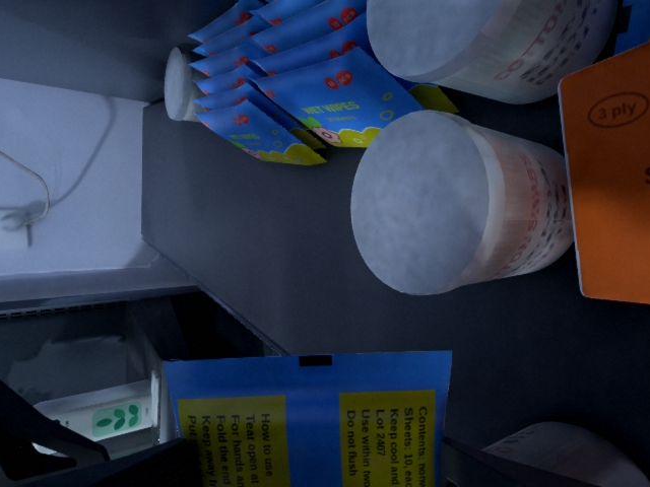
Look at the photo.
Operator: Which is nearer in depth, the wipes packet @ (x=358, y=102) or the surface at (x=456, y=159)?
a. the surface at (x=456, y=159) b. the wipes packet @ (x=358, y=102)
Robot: a. the surface at (x=456, y=159)
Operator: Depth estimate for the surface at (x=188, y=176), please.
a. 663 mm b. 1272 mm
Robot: a. 663 mm
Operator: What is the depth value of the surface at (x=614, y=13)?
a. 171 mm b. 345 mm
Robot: a. 171 mm
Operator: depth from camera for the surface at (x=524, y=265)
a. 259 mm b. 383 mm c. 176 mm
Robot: c. 176 mm
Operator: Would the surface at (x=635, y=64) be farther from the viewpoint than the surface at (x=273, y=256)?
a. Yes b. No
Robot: b. No
